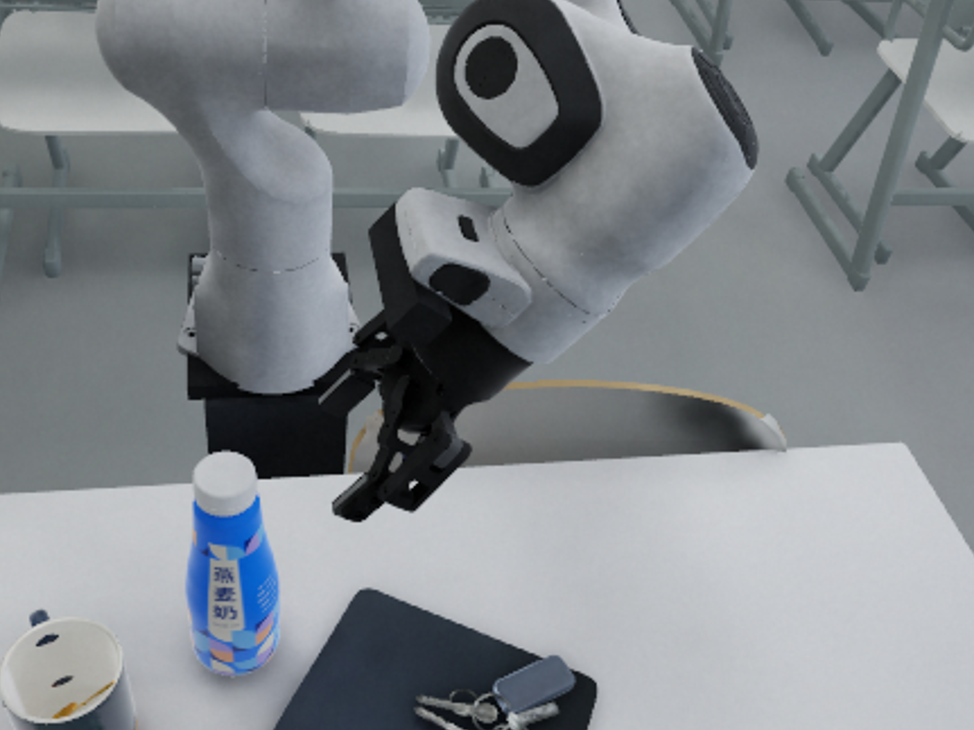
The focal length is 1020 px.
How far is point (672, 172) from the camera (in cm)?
51.7
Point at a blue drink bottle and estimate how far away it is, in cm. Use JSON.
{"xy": [249, 591], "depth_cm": 71.5}
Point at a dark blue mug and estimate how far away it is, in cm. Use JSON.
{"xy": [57, 672], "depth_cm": 73.4}
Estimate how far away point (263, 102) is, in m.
0.794
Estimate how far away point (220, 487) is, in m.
0.654
